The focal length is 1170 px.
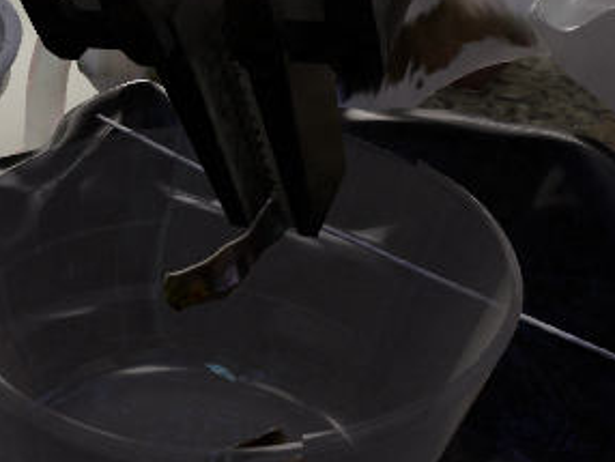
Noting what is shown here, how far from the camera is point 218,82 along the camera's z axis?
10.07 inches

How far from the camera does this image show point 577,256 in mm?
439

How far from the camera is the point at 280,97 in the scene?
247 millimetres

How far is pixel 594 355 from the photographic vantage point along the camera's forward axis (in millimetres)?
413

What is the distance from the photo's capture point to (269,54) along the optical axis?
0.758ft

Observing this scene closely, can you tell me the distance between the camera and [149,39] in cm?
23.9

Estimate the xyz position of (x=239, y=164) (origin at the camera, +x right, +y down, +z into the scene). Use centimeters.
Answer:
(-1.6, -1.6, 27.4)

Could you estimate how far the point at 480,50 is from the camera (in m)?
0.499

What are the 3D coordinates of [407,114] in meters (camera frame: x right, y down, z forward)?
(0.041, -0.049, 0.499)

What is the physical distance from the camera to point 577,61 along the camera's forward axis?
0.436 m

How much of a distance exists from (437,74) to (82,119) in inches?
6.11

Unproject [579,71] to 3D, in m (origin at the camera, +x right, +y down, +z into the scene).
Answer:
(0.098, -0.058, 0.440)

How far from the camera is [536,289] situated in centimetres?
42.7
